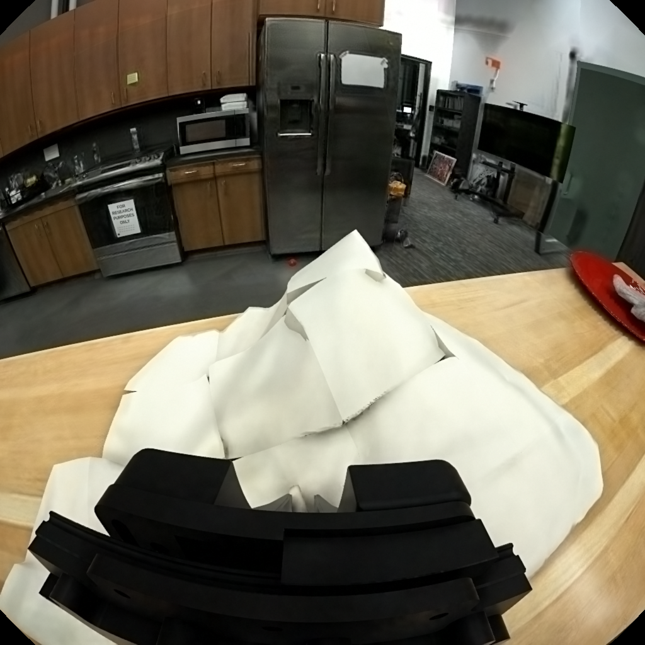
Input: distance camera the grey cloth at 618,285
Output: 32.9 cm
Input: How far is the point at 421,388 from where the picture was taken?
Output: 16.4 cm
Input: Which one is more distant from the lens: the point at 509,583 or the point at 627,392?
Output: The point at 627,392
